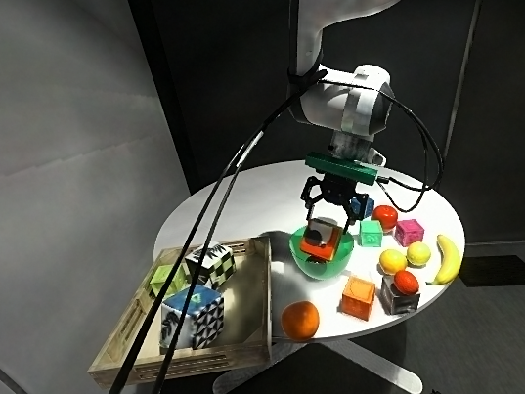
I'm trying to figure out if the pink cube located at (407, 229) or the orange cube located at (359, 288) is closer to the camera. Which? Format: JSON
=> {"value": "orange cube"}
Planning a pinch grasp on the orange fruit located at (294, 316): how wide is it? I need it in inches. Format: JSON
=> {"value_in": 2.7}
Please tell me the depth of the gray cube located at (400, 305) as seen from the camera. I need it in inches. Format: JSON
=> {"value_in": 19.0}
